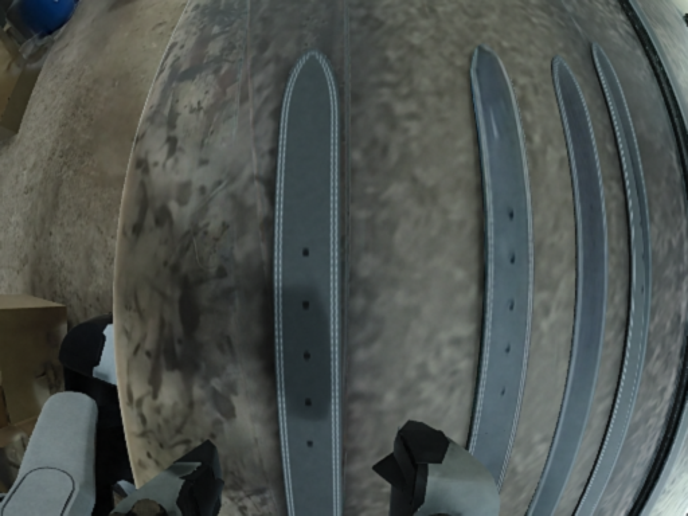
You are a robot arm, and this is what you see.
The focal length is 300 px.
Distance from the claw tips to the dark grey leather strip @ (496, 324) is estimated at 0.12 m.
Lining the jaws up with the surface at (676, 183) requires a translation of 0.34 m right and 0.16 m up.
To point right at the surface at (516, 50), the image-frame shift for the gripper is up.
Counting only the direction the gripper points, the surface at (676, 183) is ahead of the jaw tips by 0.06 m.
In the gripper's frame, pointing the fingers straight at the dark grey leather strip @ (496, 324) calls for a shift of 0.10 m right and 0.04 m up.
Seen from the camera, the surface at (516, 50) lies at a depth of 0.16 m.
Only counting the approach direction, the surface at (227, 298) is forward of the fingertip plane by 0.06 m.
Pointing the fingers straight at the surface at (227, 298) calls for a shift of 0.05 m left and 0.06 m up.
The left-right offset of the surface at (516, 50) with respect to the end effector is 0.14 m right.
